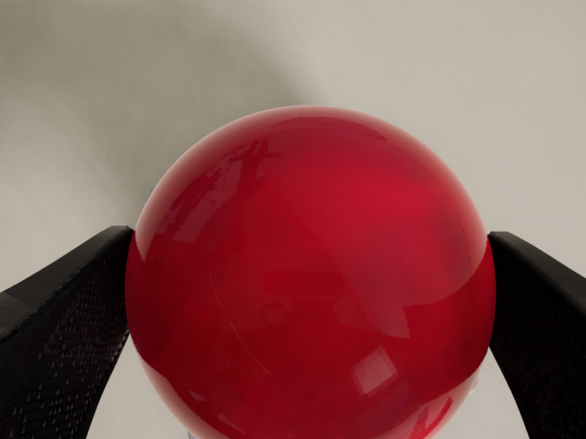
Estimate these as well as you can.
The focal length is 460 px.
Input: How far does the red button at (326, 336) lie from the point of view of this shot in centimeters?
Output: about 8.1 centimeters
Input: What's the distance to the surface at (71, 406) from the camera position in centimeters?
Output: about 9.2 centimeters
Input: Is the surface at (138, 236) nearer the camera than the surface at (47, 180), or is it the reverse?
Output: the surface at (138, 236)
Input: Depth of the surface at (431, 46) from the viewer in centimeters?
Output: about 20.6 centimeters
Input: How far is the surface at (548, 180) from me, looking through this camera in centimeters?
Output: about 19.5 centimeters
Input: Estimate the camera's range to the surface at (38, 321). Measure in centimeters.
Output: about 8.0 centimeters
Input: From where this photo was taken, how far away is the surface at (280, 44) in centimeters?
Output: about 20.6 centimeters
